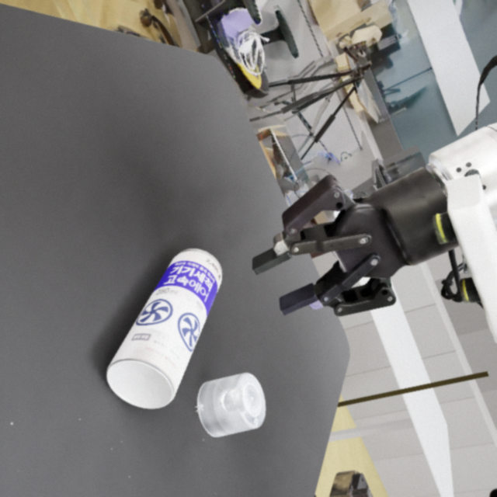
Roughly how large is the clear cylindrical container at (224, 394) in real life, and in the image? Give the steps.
Actual size ≈ 7.5 cm
Opposite edges: (198, 412), (264, 397)
Size in the image = sqrt((264 - 198)^2 + (412 - 397)^2) = 68 px
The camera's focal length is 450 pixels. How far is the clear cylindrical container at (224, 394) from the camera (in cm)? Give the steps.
Depth = focal length * actual size / size in the image = 450 * 7.5 / 68 = 49.6 cm
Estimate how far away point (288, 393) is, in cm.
66.4
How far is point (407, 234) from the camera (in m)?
0.358
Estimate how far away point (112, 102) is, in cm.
53.4
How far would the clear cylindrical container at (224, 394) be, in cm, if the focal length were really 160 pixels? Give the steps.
Depth = focal length * actual size / size in the image = 160 * 7.5 / 68 = 17.6 cm
